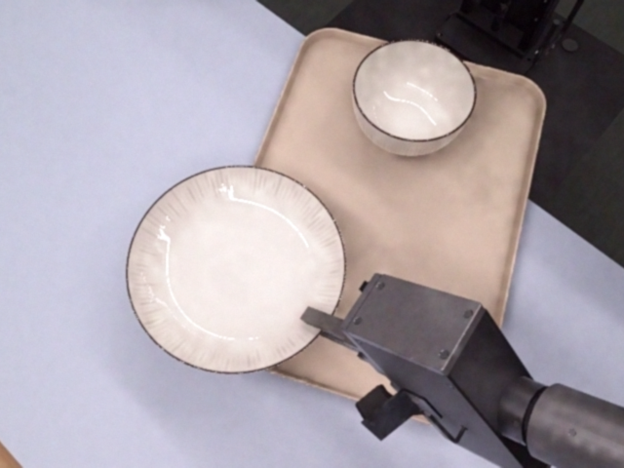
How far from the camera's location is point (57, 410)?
526 mm

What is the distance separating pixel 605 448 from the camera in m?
0.302

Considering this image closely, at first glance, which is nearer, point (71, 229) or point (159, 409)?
point (159, 409)

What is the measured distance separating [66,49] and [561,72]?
2.723 feet

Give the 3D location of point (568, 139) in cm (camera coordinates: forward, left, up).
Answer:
(103.9, -43.2, 15.8)

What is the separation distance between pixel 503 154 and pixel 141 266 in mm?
374

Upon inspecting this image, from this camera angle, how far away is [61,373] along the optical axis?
53.8 centimetres

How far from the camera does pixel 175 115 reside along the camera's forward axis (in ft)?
2.110

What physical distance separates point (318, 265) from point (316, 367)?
0.308 ft

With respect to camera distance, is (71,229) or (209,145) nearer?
(71,229)

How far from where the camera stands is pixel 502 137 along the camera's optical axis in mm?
636

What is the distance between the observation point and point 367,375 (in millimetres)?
540

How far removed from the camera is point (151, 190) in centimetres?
60.9

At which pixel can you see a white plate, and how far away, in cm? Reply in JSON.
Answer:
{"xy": [219, 273], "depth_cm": 52.1}

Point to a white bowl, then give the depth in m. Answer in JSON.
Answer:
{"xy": [437, 87], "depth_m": 0.631}

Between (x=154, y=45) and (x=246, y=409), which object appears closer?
(x=246, y=409)

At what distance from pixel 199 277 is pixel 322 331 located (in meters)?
0.117

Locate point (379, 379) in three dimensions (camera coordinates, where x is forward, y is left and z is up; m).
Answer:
(0.539, -0.059, -0.128)

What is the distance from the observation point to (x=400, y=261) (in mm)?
581
